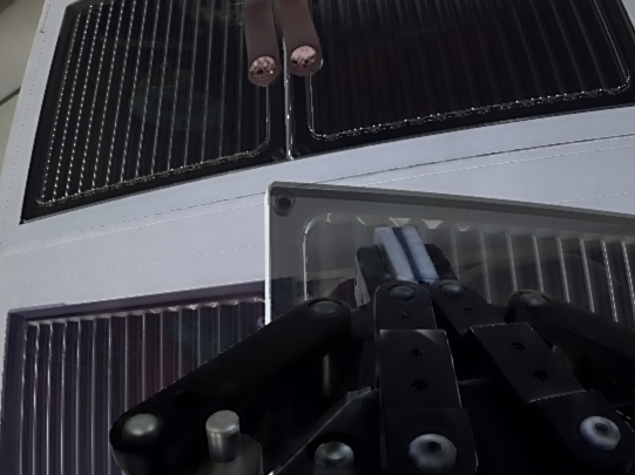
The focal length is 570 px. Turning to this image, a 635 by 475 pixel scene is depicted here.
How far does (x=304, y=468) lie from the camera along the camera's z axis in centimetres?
7.7

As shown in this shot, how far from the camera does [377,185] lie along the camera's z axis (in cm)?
27.3

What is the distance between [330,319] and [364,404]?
0.03 meters

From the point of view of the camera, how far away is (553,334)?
111mm

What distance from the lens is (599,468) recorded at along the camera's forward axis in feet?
0.22

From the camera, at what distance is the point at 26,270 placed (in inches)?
13.01

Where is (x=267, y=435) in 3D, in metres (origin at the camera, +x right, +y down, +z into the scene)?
(-0.009, 0.037, 0.102)

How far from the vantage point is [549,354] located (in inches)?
3.69

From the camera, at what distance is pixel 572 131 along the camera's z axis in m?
0.25

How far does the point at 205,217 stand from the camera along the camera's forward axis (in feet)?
0.98

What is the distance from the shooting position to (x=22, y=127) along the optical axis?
38.4 cm

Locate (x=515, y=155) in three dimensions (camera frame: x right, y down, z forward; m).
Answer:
(0.093, -0.039, 0.255)

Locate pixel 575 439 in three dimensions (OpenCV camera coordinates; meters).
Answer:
(0.037, 0.028, 0.071)

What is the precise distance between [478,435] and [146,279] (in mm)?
244
